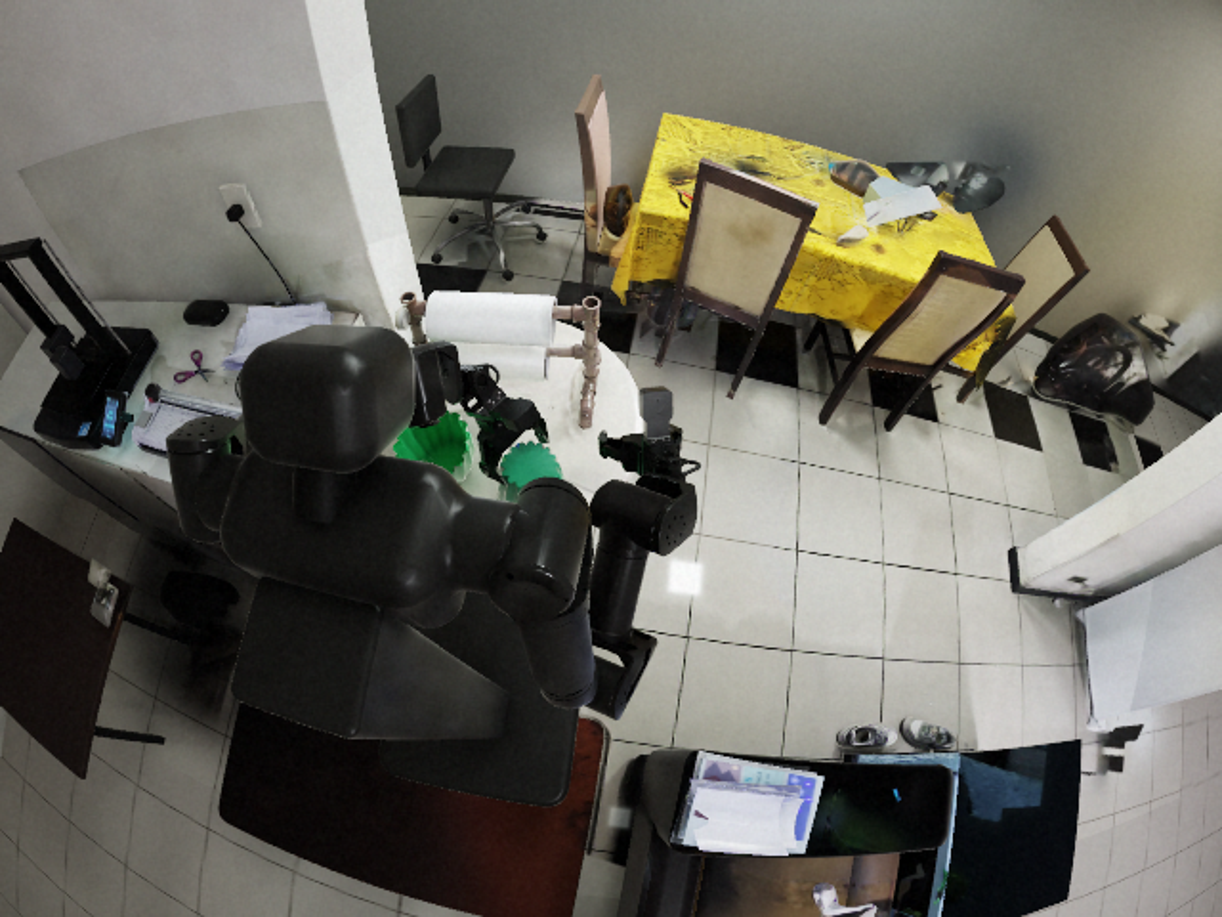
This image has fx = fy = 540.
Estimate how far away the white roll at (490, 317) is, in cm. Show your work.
Real span: about 9.6 cm
Edge pixels: (489, 343), (492, 292)
Span in the image = sqrt((492 - 489)^2 + (343 - 292)^2) = 51 px
Depth = focal length * real span / span in the image = 540 * 9.6 / 51 = 101.6 cm
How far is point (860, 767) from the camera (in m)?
1.041
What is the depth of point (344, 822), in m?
1.415
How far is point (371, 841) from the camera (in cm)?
139.7
